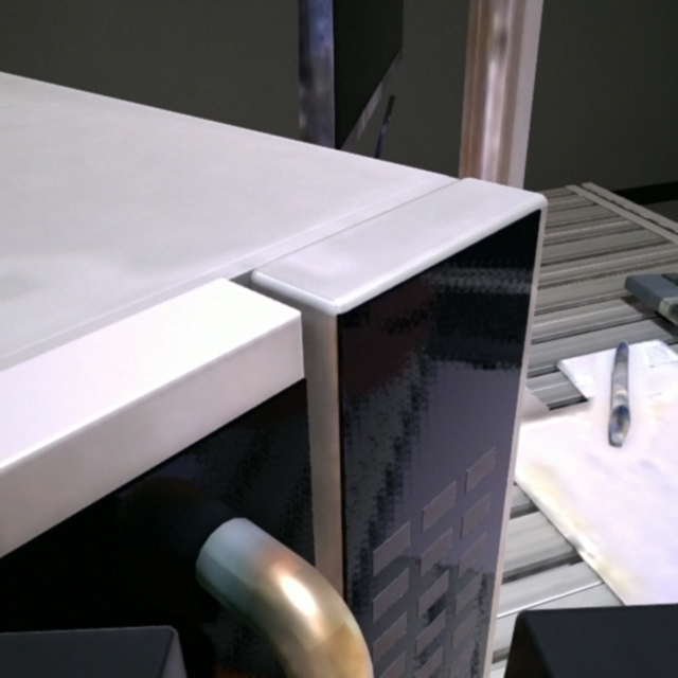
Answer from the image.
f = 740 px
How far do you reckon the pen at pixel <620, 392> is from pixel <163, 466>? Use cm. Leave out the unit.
50.0
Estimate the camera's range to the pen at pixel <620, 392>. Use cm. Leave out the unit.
55.2
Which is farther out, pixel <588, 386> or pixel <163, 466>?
pixel <588, 386>
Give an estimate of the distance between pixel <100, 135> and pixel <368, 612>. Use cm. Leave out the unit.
16.6
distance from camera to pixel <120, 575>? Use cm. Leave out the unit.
11.3
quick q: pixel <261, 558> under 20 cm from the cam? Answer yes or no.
Yes.
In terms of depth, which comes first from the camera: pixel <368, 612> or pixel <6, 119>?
pixel <368, 612>
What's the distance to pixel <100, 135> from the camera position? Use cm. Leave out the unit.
23.5
